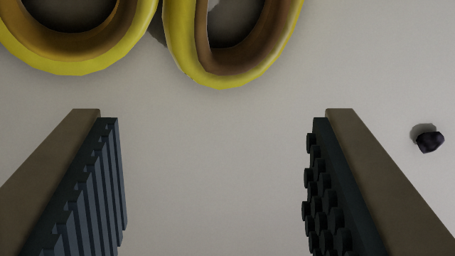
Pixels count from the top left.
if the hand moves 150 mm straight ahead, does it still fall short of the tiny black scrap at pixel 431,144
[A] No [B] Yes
[A]
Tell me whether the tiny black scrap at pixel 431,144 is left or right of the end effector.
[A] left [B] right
[B]
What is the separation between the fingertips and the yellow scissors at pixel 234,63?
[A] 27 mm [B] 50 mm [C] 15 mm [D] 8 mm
[B]
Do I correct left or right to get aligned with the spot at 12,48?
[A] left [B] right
[A]
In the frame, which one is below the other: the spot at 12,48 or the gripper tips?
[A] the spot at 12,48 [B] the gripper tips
[B]
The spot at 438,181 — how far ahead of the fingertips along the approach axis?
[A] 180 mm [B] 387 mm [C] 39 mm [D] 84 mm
[D]
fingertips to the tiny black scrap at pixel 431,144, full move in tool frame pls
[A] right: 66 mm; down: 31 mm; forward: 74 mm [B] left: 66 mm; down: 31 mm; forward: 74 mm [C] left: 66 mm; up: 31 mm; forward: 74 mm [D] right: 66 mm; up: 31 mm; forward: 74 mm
[A]
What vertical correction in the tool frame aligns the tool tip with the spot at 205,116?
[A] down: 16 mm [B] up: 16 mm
[A]
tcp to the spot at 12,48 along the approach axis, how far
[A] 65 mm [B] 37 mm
[B]
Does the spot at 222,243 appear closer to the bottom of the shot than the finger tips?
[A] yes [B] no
[A]
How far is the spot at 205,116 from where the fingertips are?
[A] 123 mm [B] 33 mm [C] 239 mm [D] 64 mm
[D]
